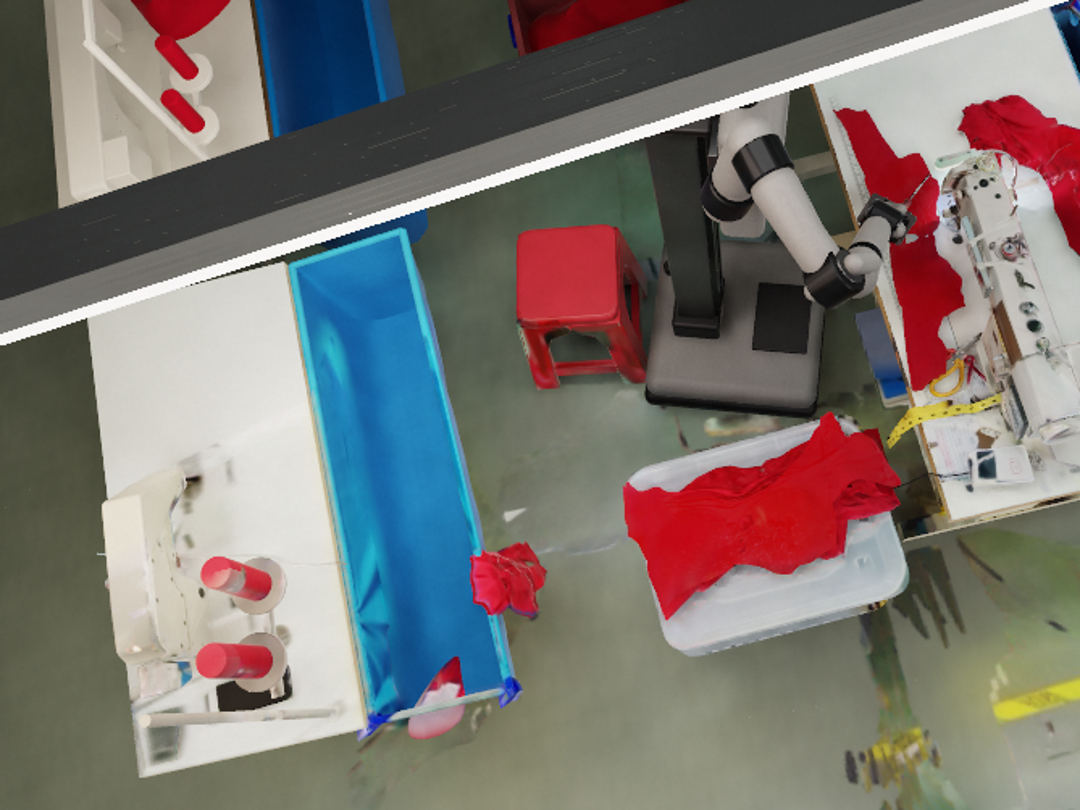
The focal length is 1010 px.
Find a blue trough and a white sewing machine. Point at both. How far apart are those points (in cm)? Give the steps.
Blue trough: pixel (420, 565), depth ≈ 246.9 cm
White sewing machine: pixel (1037, 394), depth ≈ 185.2 cm
Gap in the image plane ≈ 131.8 cm
Depth gap = 246.9 - 185.2 = 61.7 cm
Straight-line distance = √(gap in the image plane² + depth gap²) = √(131.8² + 61.7²) = 145.5 cm
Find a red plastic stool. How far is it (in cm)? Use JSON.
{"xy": [573, 279], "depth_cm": 261.0}
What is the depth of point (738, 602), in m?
2.150
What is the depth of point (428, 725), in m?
2.106
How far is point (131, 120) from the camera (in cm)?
250.1
